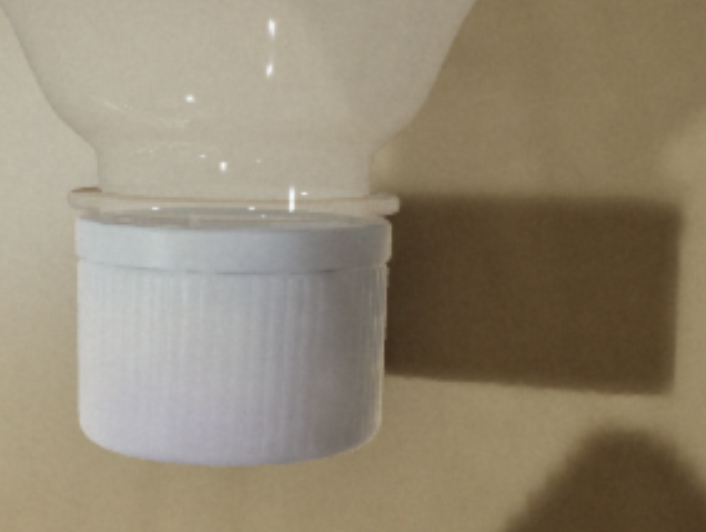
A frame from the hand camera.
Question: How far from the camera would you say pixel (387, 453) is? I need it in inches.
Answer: 6.9 inches

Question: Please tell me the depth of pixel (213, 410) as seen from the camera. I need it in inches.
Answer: 5.0 inches

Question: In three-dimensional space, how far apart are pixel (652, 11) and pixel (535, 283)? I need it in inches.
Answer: 1.3 inches

